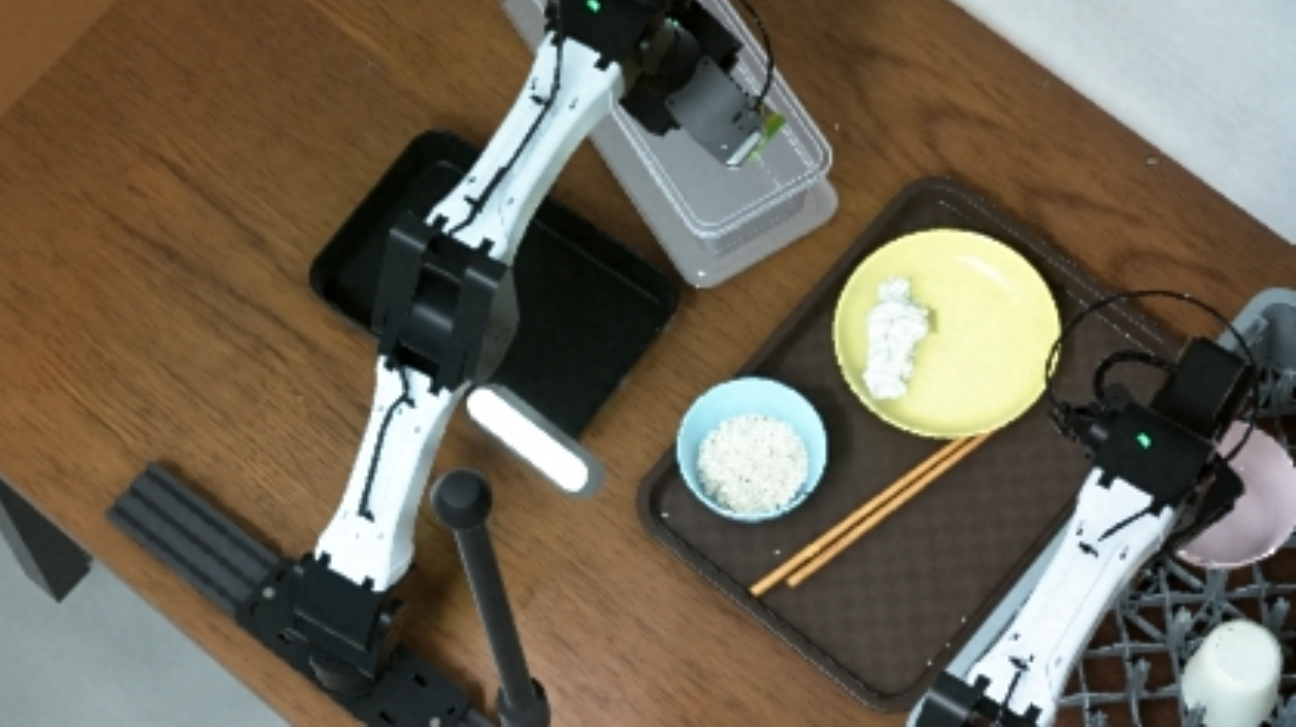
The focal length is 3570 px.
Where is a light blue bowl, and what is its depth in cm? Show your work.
Pixel: (784, 406)
Edges: (702, 399), (801, 498)
Apparent size = sqrt((801 - 702)^2 + (498 - 399)^2) = 140 px
True size: about 11.5 cm
Depth = focal length * true size / apparent size = 3570 * 11.5 / 140 = 293.2 cm
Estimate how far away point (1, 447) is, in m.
3.00
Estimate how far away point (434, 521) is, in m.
2.95
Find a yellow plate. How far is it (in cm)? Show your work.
Pixel: (975, 326)
Edges: (948, 229), (948, 435)
Apparent size = 435 - 229 = 206 px
True size: about 17.7 cm
Depth = focal length * true size / apparent size = 3570 * 17.7 / 206 = 306.7 cm
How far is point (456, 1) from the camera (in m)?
3.14
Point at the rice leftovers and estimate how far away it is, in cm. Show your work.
Pixel: (746, 471)
Edges: (702, 482), (801, 445)
Apparent size = sqrt((801 - 702)^2 + (482 - 445)^2) = 106 px
True size: about 8.7 cm
Depth = focal length * true size / apparent size = 3570 * 8.7 / 106 = 293.0 cm
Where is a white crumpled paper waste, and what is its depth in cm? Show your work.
Pixel: (904, 326)
Edges: (872, 393), (910, 288)
Apparent size = sqrt((910 - 872)^2 + (393 - 288)^2) = 112 px
True size: about 9.8 cm
Depth = focal length * true size / apparent size = 3570 * 9.8 / 112 = 312.4 cm
